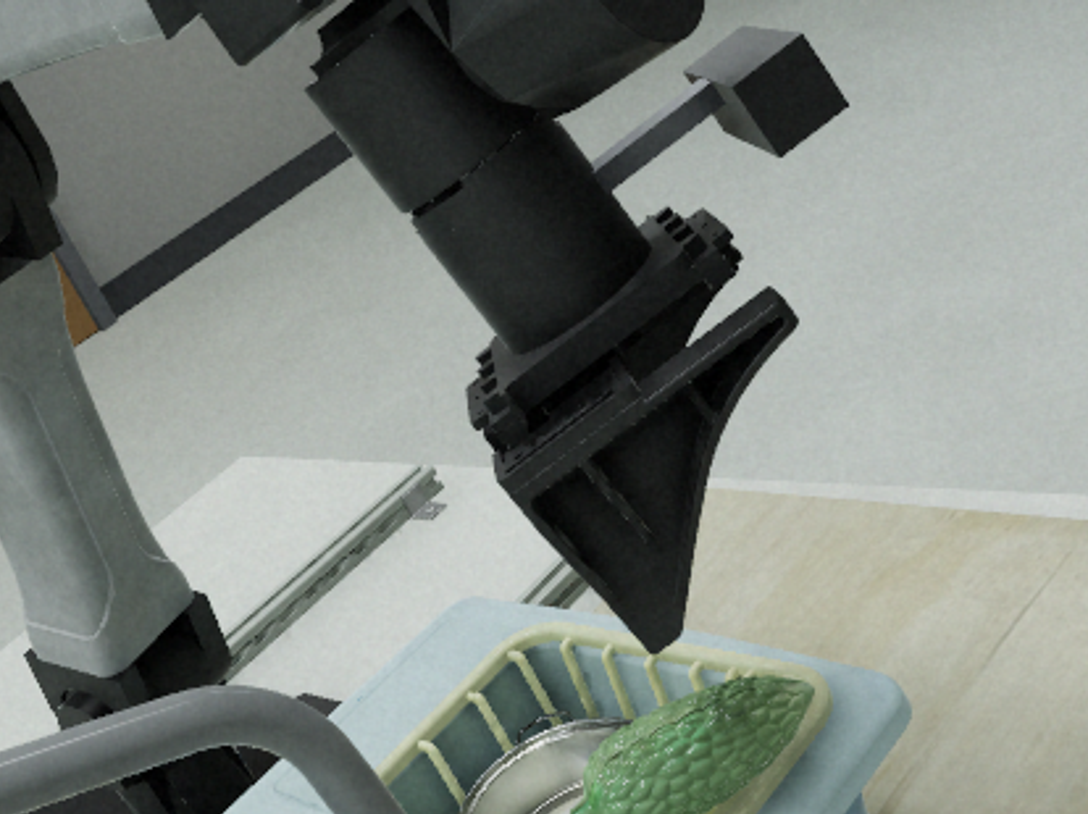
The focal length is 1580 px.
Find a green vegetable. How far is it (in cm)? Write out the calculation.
Position in the image: (660, 794)
Edges: (664, 703), (718, 803)
Apparent size = √((718 − 664)² + (803 − 703)²) = 114 px
Physical size ≈ 4.1 cm
Distance from the camera = focal length × physical size ÷ apparent size = 1580 × 4.1 ÷ 114 = 56.8 cm
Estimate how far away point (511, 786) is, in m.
0.711
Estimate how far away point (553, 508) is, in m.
0.488
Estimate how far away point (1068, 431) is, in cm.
228.0
